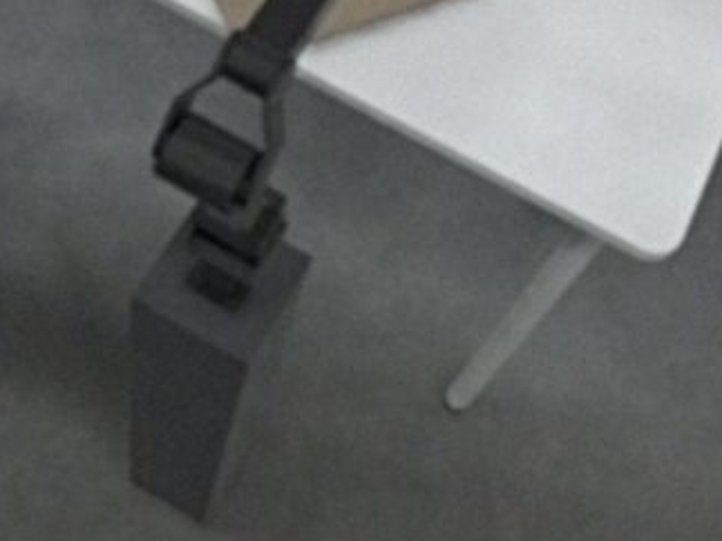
Prompt: At what distance from the camera does the point at (133, 112) appear? Give it in m. Tell me briefly.
Response: Maybe 2.14 m.

Prompt: What's the range from the camera to the point at (513, 320)? Give it in m. Answer in a sentence.
Response: I'd estimate 1.65 m.

Prompt: Give me the direct distance from the point at (513, 320) to the point at (61, 258). Give it in m. Answer in a sentence.
Response: My estimate is 0.83 m.

Prompt: Give me the difference in range between the point at (61, 258) and the point at (235, 302), the first being farther. Give it in m. Answer in a sentence.
Response: The point at (61, 258) is 0.83 m farther back.

Prompt: Is the point at (676, 168) nearer the camera than the point at (285, 466), or is it the reverse? Answer in a sentence.
Response: The point at (676, 168) is closer.

